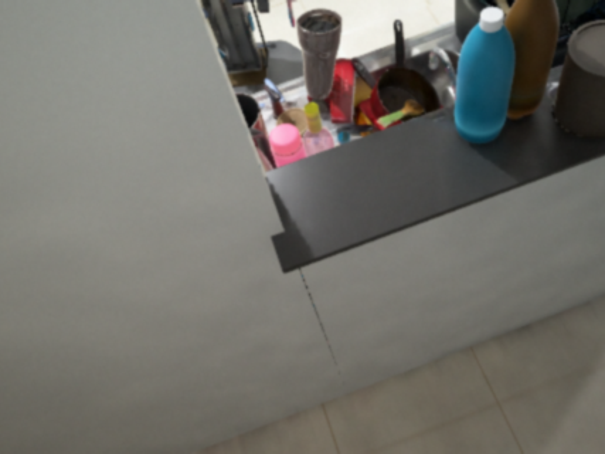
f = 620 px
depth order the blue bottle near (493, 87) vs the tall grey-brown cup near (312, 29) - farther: the tall grey-brown cup
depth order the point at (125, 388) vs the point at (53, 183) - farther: the point at (125, 388)
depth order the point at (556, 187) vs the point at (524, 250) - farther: the point at (524, 250)
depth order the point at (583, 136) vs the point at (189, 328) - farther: the point at (189, 328)
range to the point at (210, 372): 1.70 meters
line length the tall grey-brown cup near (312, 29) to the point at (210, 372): 0.95 meters
